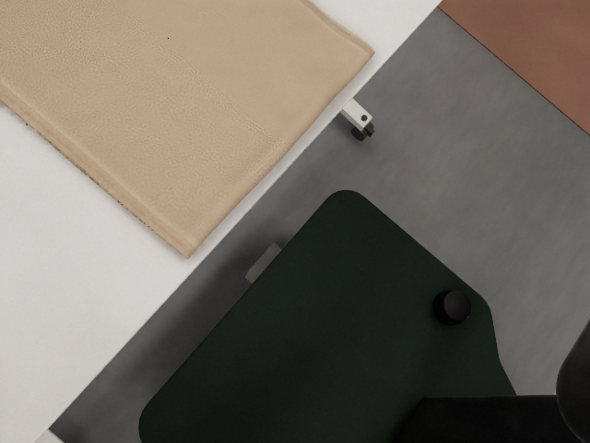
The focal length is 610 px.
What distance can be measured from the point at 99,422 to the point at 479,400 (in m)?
0.80

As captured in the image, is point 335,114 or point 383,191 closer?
point 335,114

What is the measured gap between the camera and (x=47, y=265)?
592 millimetres

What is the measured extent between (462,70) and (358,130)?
40.4 centimetres

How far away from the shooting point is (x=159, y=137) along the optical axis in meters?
0.65

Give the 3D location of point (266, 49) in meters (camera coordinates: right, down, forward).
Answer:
(-0.032, -0.197, 0.703)

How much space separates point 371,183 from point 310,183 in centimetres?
16.3

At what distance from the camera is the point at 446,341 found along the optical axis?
115.6 cm

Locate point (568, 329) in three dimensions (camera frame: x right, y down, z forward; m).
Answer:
(0.701, 0.275, 1.569)

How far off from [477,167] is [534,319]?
0.42 metres

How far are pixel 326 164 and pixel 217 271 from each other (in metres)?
0.39

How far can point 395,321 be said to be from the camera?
1145 millimetres

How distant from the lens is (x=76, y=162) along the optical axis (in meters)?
0.62

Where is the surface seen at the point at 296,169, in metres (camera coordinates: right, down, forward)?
(0.003, -0.131, 1.540)

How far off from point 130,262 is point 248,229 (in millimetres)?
862

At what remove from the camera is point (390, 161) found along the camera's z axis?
1.60 meters

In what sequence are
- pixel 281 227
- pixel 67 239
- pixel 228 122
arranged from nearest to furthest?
pixel 67 239 < pixel 228 122 < pixel 281 227

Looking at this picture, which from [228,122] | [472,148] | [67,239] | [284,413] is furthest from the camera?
[472,148]

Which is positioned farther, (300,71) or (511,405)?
(511,405)

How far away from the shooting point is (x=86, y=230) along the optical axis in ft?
2.00

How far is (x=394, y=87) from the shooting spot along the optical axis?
166.8cm

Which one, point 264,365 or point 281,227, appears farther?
point 281,227

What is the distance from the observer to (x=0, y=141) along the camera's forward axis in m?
0.61
